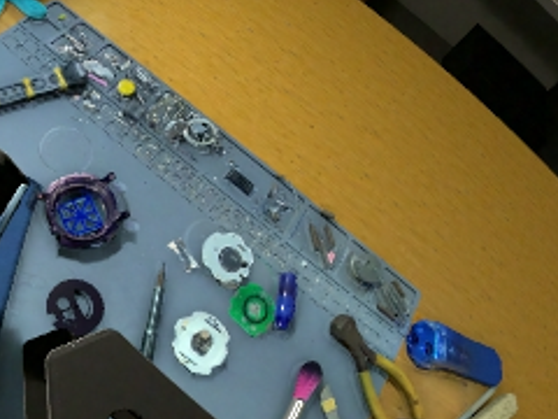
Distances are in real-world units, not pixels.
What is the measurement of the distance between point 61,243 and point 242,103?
0.679 ft

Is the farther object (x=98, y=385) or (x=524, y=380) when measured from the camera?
(x=524, y=380)

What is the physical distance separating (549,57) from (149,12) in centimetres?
116.9

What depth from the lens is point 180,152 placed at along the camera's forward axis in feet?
1.24

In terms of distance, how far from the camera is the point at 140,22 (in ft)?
1.36

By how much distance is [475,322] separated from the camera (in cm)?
45.9

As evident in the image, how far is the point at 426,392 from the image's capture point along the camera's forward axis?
40.2cm

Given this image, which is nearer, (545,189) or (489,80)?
(545,189)

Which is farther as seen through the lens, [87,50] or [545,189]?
[545,189]

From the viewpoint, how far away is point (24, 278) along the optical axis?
11.36 inches

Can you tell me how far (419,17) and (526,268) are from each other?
37.62 inches

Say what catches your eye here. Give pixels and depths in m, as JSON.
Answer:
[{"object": "dark watch dial plate", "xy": [94, 324], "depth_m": 0.297}, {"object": "grey repair mat", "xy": [49, 150], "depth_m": 0.328}, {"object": "purple watch case", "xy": [82, 208], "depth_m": 0.321}]

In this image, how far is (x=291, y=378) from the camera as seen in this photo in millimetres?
351

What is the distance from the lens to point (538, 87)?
113.3 centimetres

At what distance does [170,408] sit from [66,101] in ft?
1.05

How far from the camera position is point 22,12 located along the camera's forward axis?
35.5cm

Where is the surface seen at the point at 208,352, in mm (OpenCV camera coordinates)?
(-45, 97, 324)

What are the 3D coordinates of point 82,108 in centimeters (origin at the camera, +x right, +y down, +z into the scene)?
(-15.0, -7.7, 35.3)
